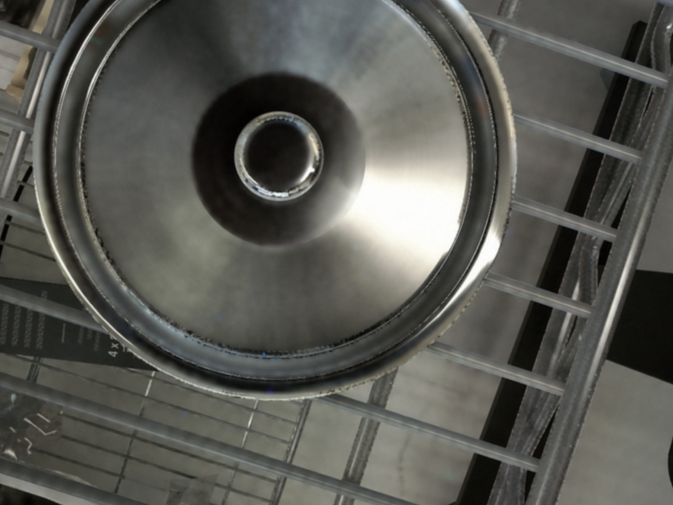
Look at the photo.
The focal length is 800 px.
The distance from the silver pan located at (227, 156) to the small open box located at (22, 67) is 422 millimeters.
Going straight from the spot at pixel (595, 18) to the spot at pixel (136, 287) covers 877 millimeters.
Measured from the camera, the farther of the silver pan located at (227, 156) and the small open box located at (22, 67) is the small open box.
